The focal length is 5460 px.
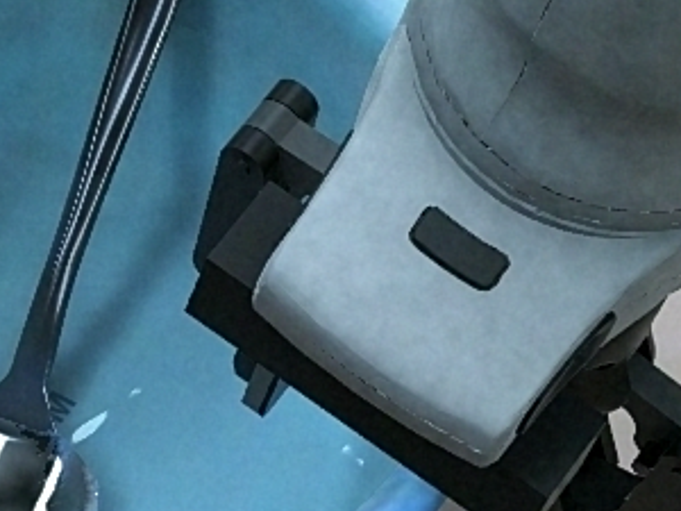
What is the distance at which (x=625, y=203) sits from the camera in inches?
45.12

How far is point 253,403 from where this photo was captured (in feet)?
4.416

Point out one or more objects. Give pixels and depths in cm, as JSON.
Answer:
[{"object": "silver ladle", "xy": [137, 60], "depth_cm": 143.1}]

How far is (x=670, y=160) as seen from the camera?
1137mm

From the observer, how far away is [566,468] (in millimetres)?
1170

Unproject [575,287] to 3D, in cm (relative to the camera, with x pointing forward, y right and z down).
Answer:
(115.4, 5.0, 0.7)

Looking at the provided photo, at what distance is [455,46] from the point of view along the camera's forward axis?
114.5cm

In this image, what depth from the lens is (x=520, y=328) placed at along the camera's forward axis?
3.775 ft

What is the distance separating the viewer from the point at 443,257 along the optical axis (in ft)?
3.778

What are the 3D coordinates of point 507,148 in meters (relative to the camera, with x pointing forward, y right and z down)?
(1.144, 0.035, -0.022)

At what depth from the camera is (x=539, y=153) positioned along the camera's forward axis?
1.141m
